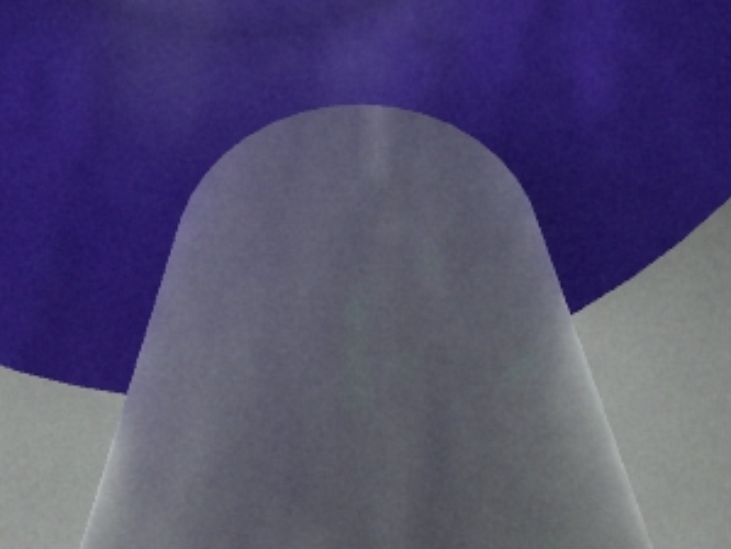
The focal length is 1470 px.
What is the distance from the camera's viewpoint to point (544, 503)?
12.7cm

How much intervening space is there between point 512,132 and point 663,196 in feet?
0.10

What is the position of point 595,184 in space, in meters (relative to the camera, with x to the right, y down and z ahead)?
(0.038, -0.015, 0.243)

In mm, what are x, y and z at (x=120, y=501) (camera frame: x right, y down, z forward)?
(-23, 21, 138)

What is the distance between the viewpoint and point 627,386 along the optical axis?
31.6cm

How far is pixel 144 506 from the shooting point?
132mm

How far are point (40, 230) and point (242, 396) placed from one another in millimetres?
125

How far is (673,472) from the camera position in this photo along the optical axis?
0.33 meters

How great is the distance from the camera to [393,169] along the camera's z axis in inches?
6.98

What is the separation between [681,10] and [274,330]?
4.58 inches

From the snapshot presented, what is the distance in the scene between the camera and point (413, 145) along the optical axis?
0.606 ft

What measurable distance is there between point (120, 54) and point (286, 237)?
0.367 feet

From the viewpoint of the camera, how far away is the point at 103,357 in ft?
0.82

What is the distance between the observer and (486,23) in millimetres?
256

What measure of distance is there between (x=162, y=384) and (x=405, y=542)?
1.73 inches

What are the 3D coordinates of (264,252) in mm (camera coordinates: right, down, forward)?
(-11, -2, 163)

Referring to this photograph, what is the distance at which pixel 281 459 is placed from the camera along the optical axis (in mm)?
127

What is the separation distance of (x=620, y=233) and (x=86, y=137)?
9.4 centimetres
